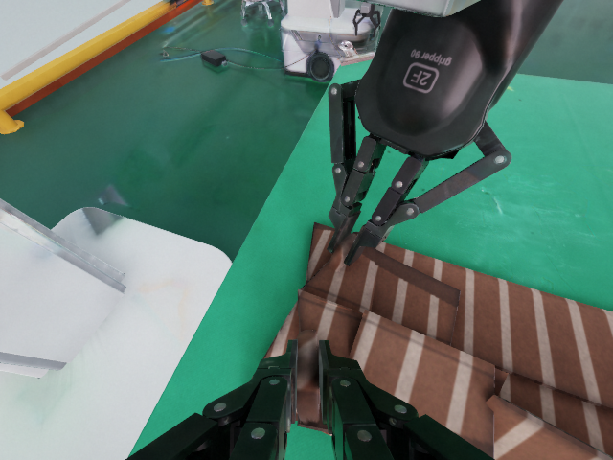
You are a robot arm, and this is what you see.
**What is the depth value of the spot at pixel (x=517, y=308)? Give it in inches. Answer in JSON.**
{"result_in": 8.0}

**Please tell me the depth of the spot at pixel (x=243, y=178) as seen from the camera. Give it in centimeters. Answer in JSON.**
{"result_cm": 125.2}

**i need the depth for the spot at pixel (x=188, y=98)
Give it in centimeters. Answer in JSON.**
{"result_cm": 169.1}

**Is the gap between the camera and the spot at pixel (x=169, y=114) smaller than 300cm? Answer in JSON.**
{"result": true}

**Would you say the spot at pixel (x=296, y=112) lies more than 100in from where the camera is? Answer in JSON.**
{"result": false}

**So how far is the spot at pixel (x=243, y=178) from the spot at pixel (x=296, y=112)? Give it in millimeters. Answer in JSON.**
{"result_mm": 624}

